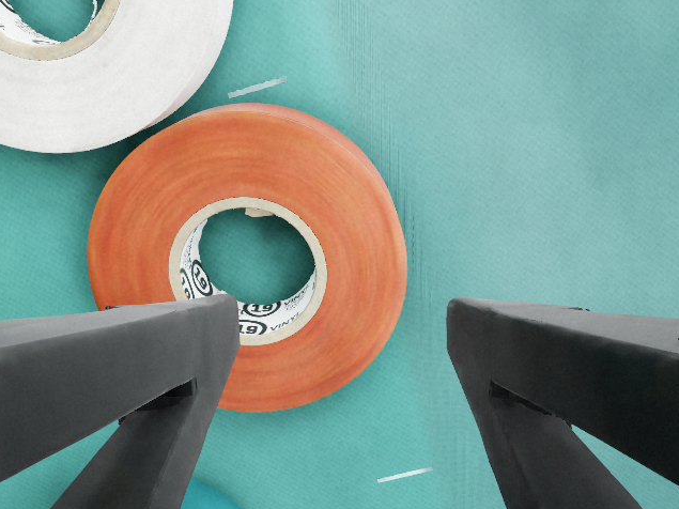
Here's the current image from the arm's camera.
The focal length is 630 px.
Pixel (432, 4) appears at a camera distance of 0.164 m.
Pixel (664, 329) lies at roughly 0.064 m from the camera.
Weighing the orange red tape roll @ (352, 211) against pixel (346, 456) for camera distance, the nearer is the orange red tape roll @ (352, 211).
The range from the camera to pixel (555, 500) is 0.082 m.
